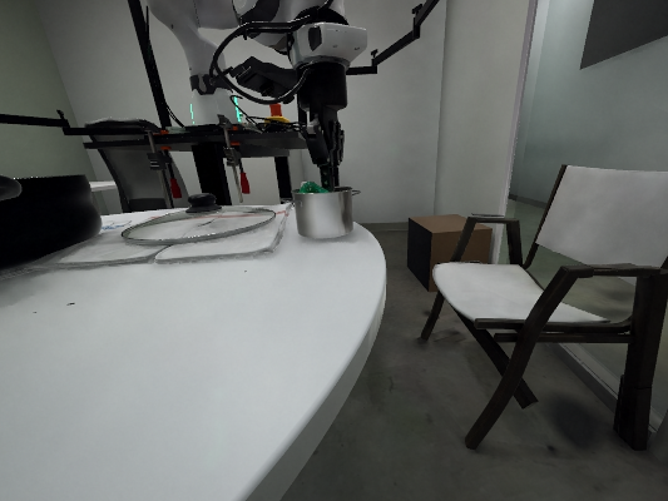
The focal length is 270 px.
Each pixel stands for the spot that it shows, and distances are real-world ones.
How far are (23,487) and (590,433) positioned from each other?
118.3cm

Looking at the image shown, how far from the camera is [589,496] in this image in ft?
2.019

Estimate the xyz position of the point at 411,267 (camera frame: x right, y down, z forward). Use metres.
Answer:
(0.566, 0.124, 1.886)

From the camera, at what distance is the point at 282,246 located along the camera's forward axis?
37.3cm

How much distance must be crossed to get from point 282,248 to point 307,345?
0.210 meters

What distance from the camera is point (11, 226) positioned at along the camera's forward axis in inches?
12.88

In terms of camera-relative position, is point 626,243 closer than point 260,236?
No

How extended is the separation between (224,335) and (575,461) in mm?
1027

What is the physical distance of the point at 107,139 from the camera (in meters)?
1.508

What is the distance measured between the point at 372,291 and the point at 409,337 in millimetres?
1107

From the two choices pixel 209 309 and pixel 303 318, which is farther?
pixel 209 309

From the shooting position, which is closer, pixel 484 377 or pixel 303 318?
pixel 303 318

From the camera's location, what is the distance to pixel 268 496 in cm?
10.6

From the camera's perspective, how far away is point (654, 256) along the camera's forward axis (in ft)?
2.051

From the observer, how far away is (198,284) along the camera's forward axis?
27.0 cm

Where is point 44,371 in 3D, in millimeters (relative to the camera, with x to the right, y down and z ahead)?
(-172, 72, 168)

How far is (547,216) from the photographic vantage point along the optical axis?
0.949 meters
